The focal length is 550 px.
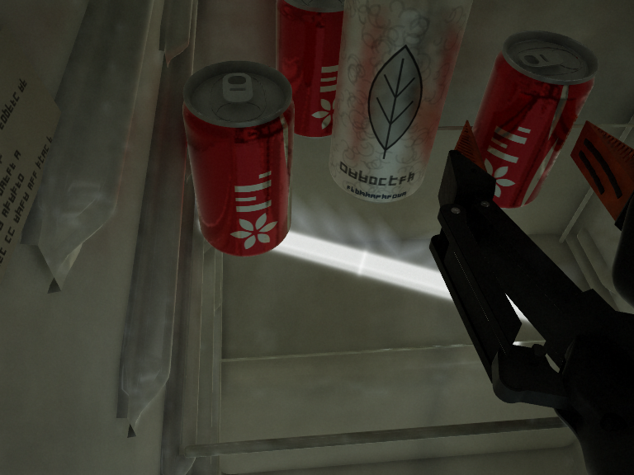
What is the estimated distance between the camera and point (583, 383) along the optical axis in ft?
0.689

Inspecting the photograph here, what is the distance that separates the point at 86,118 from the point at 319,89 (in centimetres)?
24.6

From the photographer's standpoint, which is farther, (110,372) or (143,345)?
(143,345)

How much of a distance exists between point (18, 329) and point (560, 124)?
0.294 metres

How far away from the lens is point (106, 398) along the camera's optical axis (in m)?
0.168

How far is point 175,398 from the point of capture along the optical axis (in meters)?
0.272

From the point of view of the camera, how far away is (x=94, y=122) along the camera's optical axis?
0.462 feet

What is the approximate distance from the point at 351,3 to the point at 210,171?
111 millimetres

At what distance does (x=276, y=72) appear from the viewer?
0.923 feet

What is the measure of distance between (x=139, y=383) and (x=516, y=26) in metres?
0.378

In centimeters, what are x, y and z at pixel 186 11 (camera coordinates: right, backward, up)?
(-7.7, -32.3, 13.3)

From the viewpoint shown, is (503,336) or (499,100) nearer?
(503,336)

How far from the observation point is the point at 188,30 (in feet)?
1.025

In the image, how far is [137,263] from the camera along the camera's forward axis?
212 millimetres

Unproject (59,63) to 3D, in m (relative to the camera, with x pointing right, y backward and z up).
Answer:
(-0.065, -0.138, 0.044)

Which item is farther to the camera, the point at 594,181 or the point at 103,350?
the point at 594,181

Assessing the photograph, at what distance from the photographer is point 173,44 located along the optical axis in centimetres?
29.9
